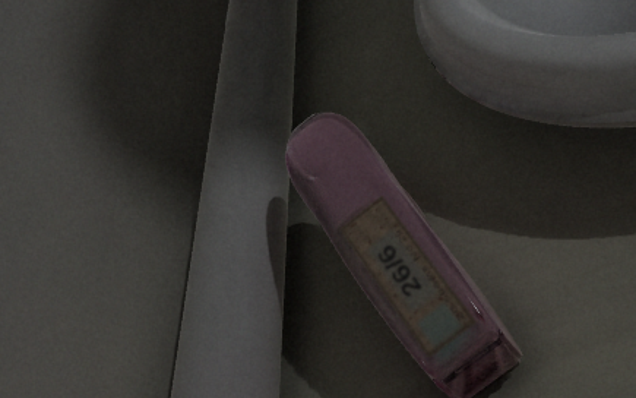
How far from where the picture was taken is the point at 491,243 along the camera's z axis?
0.247 meters

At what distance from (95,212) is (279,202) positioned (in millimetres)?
70

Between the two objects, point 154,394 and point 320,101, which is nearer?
point 154,394

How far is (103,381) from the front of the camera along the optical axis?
0.824ft

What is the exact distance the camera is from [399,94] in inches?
12.72

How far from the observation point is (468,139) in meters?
0.283

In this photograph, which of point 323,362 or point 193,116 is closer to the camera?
point 323,362

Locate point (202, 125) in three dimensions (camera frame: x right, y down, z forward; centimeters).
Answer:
(-5.4, -3.4, 36.5)

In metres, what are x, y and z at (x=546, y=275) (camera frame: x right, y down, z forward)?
(0.068, 0.023, 0.228)

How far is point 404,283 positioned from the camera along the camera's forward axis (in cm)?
20.7

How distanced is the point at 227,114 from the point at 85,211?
0.230 ft

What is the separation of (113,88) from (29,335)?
136mm

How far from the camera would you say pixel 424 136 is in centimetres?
29.8

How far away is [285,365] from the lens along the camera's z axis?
26.7cm

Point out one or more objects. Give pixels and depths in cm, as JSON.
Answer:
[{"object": "pink stapler", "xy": [399, 243], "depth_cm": 21.2}]

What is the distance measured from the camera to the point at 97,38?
1.161 feet

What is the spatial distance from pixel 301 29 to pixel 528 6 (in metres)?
0.176

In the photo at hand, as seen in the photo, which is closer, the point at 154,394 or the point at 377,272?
the point at 377,272
